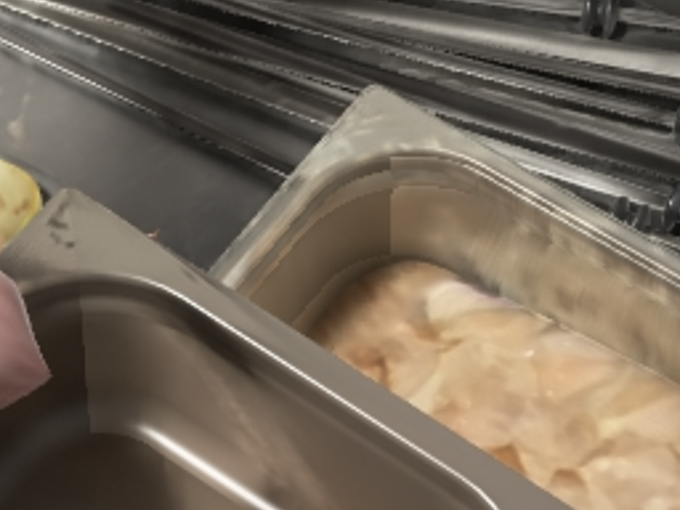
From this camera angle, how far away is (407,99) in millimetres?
2477

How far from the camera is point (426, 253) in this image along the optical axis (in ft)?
7.915

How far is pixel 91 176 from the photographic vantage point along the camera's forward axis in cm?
246.3

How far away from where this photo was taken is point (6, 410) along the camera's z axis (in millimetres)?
2119

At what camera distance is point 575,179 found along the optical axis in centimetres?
245.1
